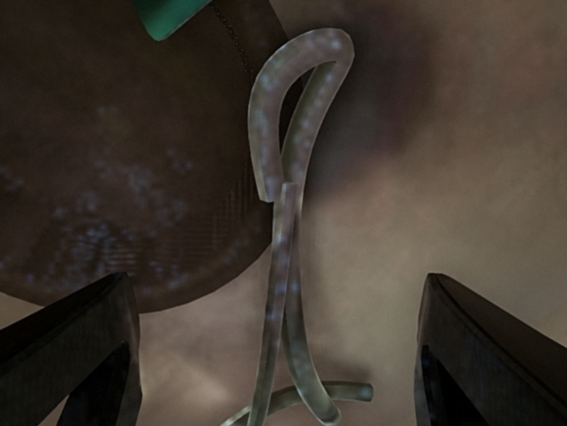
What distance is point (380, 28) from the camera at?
Roughly 9.8 centimetres

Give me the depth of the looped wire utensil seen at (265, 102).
Roughly 8.8 centimetres

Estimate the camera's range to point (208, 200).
Roughly 13.6 centimetres

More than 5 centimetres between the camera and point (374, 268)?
Yes

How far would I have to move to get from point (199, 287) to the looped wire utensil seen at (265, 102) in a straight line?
Roughly 6.0 centimetres

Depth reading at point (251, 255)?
Roughly 12.4 centimetres

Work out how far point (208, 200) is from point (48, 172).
Roughly 4.2 centimetres

